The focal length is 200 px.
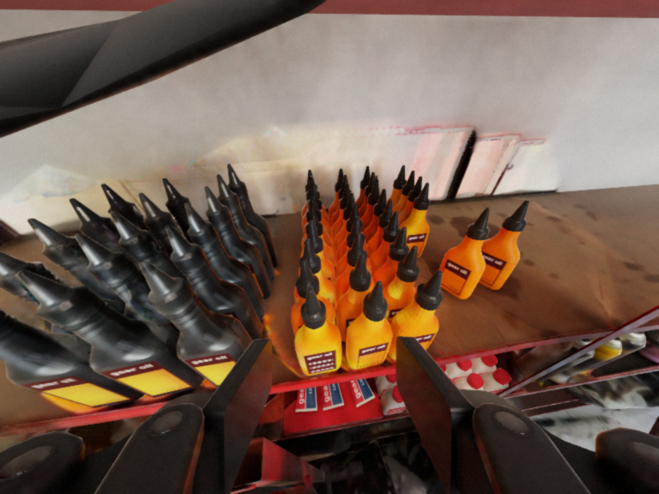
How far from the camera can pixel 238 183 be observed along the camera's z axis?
297mm

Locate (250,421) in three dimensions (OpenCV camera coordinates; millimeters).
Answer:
(-24, 53, 61)

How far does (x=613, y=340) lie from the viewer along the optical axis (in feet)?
1.510

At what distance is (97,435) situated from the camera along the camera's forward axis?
50.5 centimetres

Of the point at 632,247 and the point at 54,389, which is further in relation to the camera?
the point at 632,247

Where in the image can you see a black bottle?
[229,340]

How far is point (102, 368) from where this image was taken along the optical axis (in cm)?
18.3

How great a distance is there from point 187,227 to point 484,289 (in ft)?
1.618

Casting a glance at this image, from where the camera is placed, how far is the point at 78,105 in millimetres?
21

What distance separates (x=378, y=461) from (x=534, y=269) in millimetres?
987

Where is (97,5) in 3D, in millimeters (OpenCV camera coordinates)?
(-327, -340, 283)

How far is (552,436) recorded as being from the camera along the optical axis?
4.2 cm

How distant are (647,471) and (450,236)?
20.21 inches

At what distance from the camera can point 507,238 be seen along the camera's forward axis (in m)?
0.311

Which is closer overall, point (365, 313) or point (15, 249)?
point (365, 313)

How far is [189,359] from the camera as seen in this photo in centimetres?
19.4

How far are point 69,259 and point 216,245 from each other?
0.432ft
